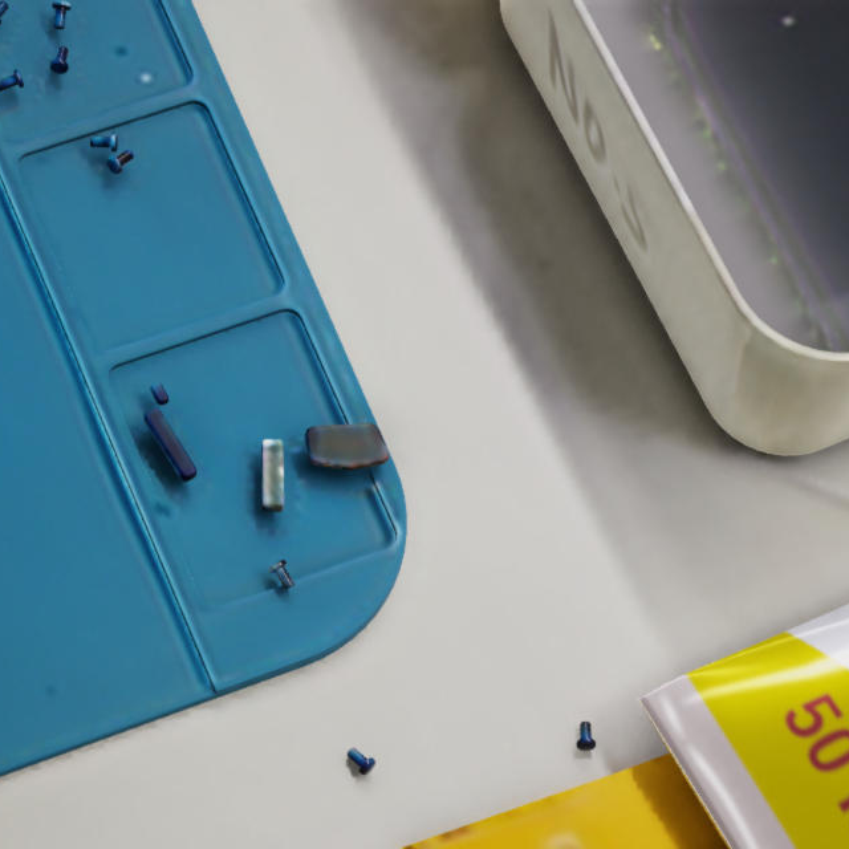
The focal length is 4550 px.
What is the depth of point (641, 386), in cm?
59.2
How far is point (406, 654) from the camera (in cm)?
57.3
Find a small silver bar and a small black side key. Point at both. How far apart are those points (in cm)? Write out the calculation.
Small silver bar: at (268, 451), depth: about 57.6 cm
Small black side key: at (186, 472), depth: about 57.3 cm
Gap across the image: about 1.1 cm
Depth gap = 57.6 - 57.3 = 0.3 cm
Distance = sqrt(gap across the image^2 + depth gap^2) = sqrt(1.1^2 + 0.3^2) = 1.1 cm
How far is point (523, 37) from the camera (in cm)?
60.0
